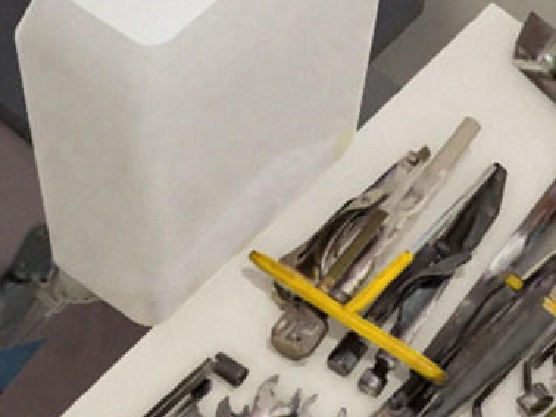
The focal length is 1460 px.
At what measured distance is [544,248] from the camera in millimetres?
1033

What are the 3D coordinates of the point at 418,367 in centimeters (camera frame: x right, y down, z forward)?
(9.3, 10.5, 97.1)

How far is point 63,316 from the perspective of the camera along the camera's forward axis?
3.738 feet

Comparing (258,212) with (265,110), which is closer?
(265,110)

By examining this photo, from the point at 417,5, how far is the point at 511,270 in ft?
0.748

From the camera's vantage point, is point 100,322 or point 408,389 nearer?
point 408,389

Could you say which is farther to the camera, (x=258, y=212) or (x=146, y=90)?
(x=258, y=212)

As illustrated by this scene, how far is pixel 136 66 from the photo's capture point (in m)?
0.724

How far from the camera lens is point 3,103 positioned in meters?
1.054

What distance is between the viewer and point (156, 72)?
0.726 meters

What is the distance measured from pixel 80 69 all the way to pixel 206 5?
0.237 feet

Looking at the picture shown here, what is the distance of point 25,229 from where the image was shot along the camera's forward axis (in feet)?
3.430

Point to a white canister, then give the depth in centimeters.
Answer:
(215, 2), 73.0 centimeters

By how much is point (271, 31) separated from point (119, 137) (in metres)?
0.101

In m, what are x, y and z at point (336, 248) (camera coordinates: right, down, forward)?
(0.040, 0.028, 1.016)

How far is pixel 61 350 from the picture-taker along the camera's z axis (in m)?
1.182

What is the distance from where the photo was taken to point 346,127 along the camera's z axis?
0.995 metres

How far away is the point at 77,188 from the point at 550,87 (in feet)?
1.357
